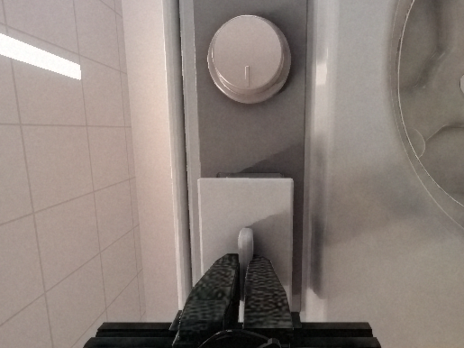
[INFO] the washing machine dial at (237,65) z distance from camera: 13.5cm
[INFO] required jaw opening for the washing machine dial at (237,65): 4.9cm
